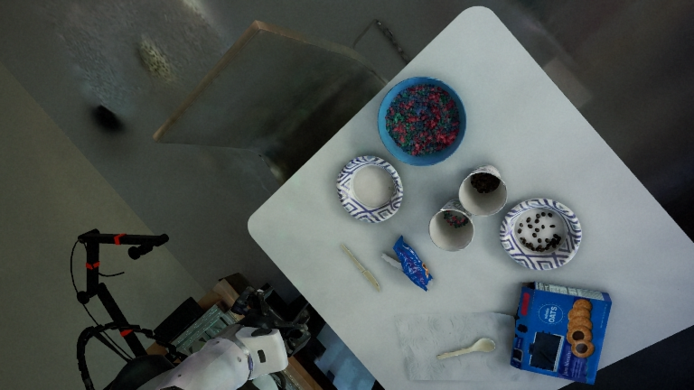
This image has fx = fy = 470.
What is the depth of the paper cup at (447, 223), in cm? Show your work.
True size ≈ 9.0 cm
Opposite edges: (437, 211), (468, 245)
Size in pixels = √((468 - 437)² + (245 - 211)²) = 46 px
Distance from the camera = focal length · true size / size in pixels = 470 · 9.0 / 46 = 92.0 cm
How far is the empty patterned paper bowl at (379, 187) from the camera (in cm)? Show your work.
True size ≈ 15.1 cm
Opposite edges: (354, 158), (384, 219)
Size in pixels = √((384 - 354)² + (219 - 158)²) = 68 px
Distance from the camera = focal length · true size / size in pixels = 470 · 15.1 / 68 = 104.4 cm
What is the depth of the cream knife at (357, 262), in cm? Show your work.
True size ≈ 13.9 cm
Opposite edges: (341, 244), (379, 288)
Size in pixels = √((379 - 341)² + (288 - 244)²) = 58 px
Distance from the camera = focal length · true size / size in pixels = 470 · 13.9 / 58 = 112.6 cm
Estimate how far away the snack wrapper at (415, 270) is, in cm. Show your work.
True size ≈ 12.6 cm
Opposite edges: (393, 247), (430, 287)
Size in pixels = √((430 - 393)² + (287 - 247)²) = 54 px
Distance from the camera = focal length · true size / size in pixels = 470 · 12.6 / 54 = 109.7 cm
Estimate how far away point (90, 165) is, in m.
2.33
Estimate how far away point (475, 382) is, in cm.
111.9
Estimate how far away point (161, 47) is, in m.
2.01
